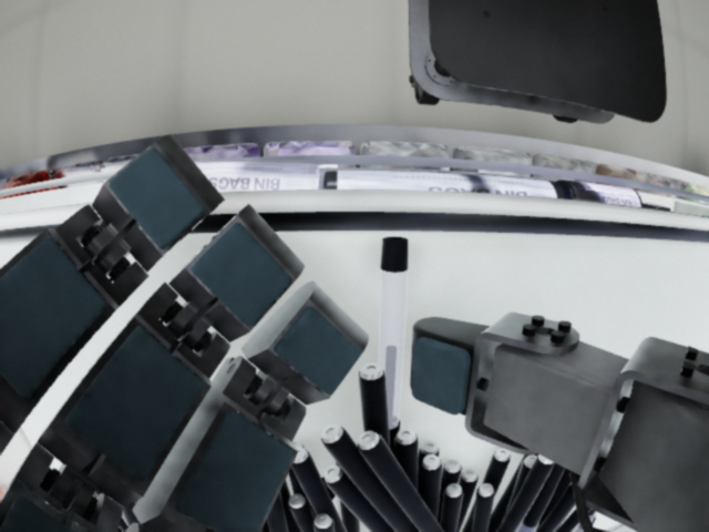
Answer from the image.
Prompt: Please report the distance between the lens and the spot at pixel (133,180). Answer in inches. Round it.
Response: 3 inches.

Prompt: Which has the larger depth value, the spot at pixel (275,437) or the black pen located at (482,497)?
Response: The black pen located at (482,497).

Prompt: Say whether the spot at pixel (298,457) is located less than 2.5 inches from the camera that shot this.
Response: No.

